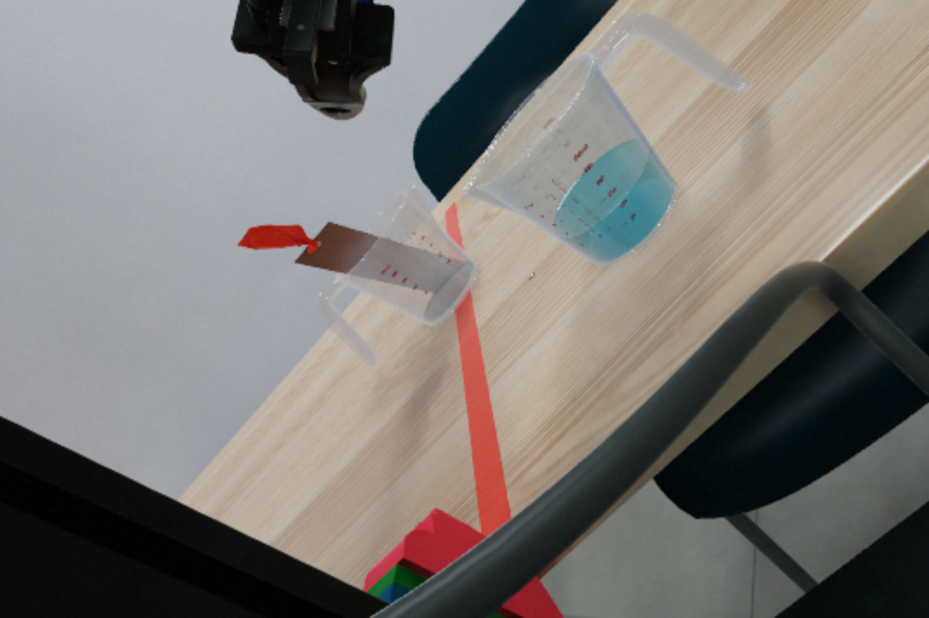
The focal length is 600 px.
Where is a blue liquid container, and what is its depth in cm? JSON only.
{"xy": [625, 198], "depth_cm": 31.4}
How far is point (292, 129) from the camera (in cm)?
131.7
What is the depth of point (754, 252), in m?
0.26
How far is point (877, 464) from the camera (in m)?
0.93
